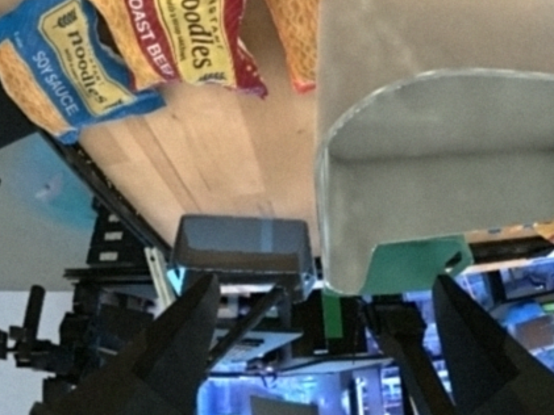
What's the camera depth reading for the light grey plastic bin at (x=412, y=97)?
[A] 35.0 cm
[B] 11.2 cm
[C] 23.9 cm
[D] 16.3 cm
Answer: D
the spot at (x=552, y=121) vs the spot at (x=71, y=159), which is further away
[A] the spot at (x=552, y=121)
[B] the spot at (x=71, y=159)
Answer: B
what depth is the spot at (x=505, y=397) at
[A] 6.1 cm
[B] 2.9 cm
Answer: A
